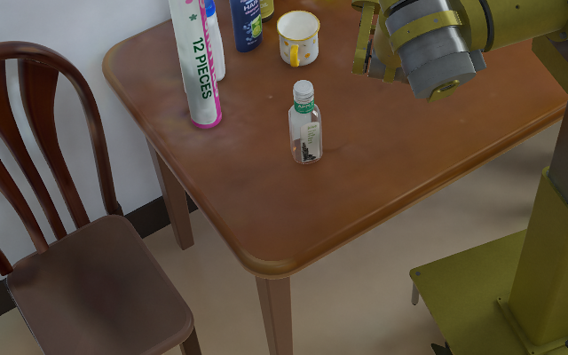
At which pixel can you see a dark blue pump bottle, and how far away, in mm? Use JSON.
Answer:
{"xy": [246, 13], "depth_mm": 2078}

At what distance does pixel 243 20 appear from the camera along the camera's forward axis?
6.861 feet

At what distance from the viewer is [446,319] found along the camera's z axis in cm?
222.7

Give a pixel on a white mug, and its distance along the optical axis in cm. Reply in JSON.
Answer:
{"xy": [293, 45], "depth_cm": 206.6}

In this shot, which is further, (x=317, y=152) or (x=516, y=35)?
(x=317, y=152)

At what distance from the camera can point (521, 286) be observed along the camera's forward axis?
2113 millimetres

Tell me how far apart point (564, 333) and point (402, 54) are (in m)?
1.123

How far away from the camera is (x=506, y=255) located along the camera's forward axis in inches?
92.02

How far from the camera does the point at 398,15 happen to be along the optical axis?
1288 mm

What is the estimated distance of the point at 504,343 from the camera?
2178 millimetres

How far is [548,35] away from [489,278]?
102.7 centimetres

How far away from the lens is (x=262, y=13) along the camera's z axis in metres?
2.206

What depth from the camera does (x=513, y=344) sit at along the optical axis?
2.175m

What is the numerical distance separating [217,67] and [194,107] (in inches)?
6.13

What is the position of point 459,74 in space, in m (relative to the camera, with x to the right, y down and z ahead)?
(0.245, -0.143, 1.263)

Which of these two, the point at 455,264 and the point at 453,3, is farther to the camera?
the point at 455,264

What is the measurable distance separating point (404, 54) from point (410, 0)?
3.02 inches

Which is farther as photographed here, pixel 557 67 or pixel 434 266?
pixel 434 266

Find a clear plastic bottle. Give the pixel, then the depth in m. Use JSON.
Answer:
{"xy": [305, 142], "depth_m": 1.878}

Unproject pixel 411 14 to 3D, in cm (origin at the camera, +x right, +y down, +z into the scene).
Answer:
(18.0, -23.0, 127.7)
